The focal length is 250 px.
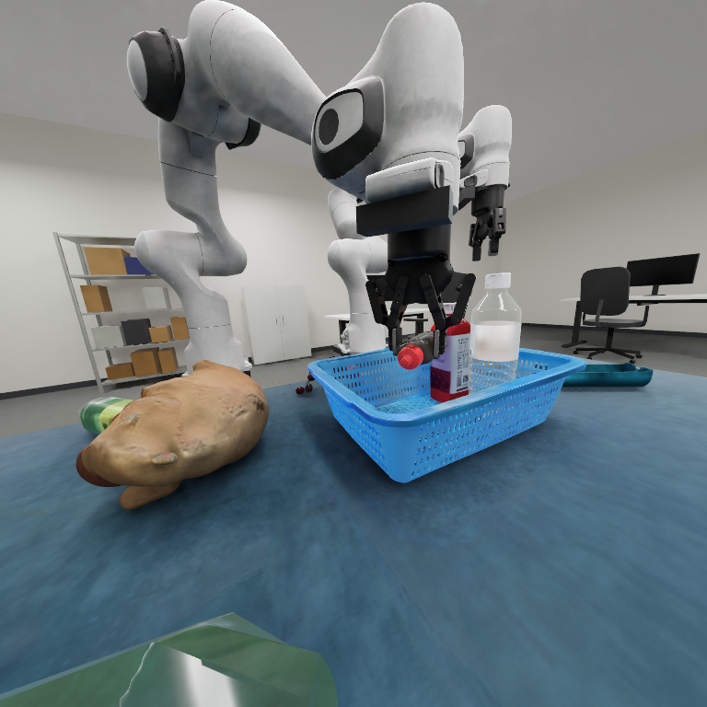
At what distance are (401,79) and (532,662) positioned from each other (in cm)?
45.3

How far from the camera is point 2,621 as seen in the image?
6.88 inches

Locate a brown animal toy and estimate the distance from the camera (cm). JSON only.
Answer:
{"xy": [144, 440], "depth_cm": 22.2}

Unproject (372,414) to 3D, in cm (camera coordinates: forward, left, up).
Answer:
(22.4, -1.7, -5.5)

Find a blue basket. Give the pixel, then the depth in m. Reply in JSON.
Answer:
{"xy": [399, 437], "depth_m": 0.236}

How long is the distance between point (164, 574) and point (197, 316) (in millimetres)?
594

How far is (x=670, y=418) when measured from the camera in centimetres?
38.1

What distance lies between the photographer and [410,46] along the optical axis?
230 mm

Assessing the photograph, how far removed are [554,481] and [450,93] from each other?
16.15 inches

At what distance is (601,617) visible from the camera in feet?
0.520

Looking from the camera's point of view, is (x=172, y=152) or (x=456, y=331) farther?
(x=172, y=152)

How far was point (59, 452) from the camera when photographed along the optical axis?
0.388 meters

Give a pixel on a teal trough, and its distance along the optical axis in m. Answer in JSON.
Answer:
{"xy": [605, 377], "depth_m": 0.484}

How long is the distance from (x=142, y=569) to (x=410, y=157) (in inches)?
17.44

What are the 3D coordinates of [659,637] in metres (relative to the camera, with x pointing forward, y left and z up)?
(0.148, -0.183, -0.170)

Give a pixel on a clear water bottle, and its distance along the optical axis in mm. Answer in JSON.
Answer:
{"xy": [494, 312], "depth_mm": 340}

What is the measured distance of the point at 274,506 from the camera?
0.260 metres

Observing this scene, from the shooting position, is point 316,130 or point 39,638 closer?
point 39,638

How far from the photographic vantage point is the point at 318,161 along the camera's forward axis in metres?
0.305

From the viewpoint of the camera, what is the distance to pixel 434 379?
47.1 centimetres

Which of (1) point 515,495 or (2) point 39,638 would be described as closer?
(2) point 39,638
